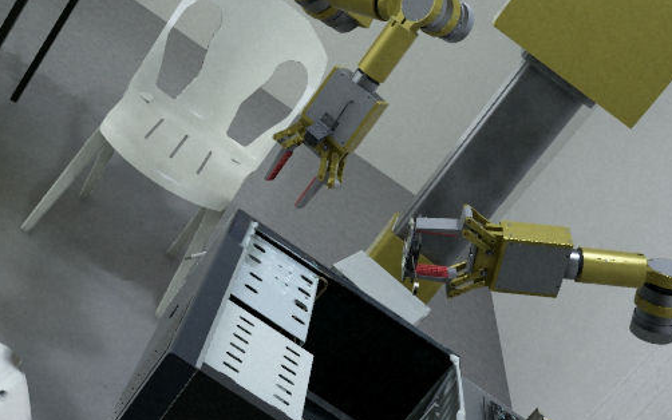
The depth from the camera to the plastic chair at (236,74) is 3.1 m.
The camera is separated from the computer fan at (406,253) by 1.4 m.
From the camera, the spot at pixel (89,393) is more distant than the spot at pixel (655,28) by 0.7 m.
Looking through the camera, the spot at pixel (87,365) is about 2.5 m away.
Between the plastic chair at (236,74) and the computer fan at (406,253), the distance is 1.7 m.
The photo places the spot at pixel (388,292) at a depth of 1.7 m.
